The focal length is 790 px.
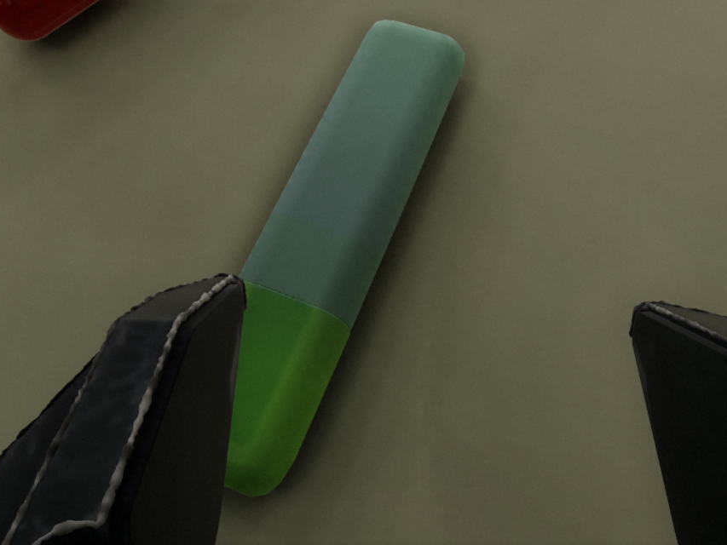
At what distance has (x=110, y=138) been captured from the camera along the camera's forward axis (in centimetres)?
19.8

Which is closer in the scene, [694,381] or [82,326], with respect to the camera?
[694,381]

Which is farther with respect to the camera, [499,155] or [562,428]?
[499,155]

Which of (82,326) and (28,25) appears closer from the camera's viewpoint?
(82,326)

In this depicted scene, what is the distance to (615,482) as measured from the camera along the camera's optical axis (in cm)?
15.5

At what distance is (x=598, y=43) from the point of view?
0.196 m

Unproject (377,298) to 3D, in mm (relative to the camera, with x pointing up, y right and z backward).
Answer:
(-6, 3, -175)

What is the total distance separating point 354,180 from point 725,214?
0.083m

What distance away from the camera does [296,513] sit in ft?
0.519

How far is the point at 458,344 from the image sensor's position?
0.169 m

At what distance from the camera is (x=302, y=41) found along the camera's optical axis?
8.05 inches

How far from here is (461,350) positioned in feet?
0.552

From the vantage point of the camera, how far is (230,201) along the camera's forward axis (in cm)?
18.8

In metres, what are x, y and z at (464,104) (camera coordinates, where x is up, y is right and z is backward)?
(0.041, 0.024, -0.192)

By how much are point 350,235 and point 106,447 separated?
0.105 metres

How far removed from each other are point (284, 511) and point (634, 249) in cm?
9.3

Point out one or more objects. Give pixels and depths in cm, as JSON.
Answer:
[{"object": "green highlighter", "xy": [401, 79], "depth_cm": 17.9}]

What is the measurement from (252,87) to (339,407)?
0.086 metres
